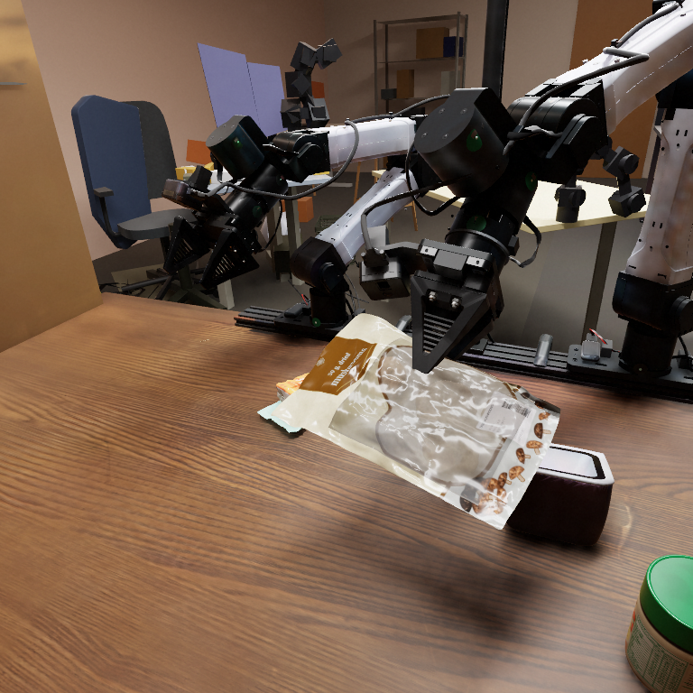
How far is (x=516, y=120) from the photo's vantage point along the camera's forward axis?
18.50 inches

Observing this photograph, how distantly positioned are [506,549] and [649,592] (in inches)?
6.04

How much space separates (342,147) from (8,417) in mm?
636

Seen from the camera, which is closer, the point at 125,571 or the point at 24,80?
the point at 125,571

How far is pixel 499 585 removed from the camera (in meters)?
0.47

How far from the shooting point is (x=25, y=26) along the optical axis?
2.953 ft

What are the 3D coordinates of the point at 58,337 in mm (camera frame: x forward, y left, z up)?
(990, 555, 16)

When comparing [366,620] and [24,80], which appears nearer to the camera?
[366,620]

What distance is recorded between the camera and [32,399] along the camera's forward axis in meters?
0.79

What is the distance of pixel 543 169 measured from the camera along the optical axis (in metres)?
0.46

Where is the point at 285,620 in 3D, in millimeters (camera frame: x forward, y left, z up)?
(445, 53, -237)

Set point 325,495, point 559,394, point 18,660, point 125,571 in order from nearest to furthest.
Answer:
point 18,660
point 125,571
point 325,495
point 559,394

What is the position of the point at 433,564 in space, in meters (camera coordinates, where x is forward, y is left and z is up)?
(0.490, -0.083, -0.207)

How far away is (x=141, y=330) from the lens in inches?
39.46

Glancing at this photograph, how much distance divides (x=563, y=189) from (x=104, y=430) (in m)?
1.45

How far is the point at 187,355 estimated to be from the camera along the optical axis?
0.90 metres

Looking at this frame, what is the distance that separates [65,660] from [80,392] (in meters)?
0.46

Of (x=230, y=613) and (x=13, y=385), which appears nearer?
(x=230, y=613)

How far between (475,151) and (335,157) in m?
0.41

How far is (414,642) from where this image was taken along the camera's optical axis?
16.62 inches

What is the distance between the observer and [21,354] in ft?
3.06

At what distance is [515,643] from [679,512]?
0.25 meters

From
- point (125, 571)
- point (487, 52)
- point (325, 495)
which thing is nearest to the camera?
point (125, 571)
